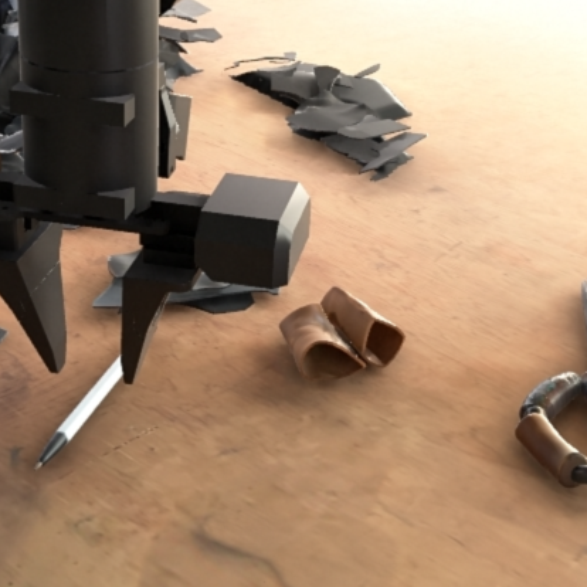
**Question:** Camera-to-point column 213, row 372 range, in millimetres?
**Answer:** 689

**Question:** Please give distance of point column 213, row 372 from the curled leather sleeve seen at column 373, row 338. Measure in millimetres.
**Answer:** 95

**Question:** Point column 484, row 569 nearer to the lens than the curled leather sleeve seen at column 373, row 338?
**Answer:** yes

**Question:** how far between point column 336, row 502 and point column 397, row 258
Measure in millimetres.
**Answer:** 268

**Question:** which is nearer, point column 397, row 258 or point column 431, row 23
**Answer:** point column 397, row 258

**Question:** Depth order question: does point column 336, row 502 come after point column 219, row 118 going away from the camera?
**Answer:** no

**Question:** How far apart are point column 431, row 23 and point column 219, row 118 in real space, point to point, in millimetres?
**Answer:** 398

**Question:** If I'm looking through this camera, how far away is point column 540, row 26, in millimetres?
**Answer:** 1366

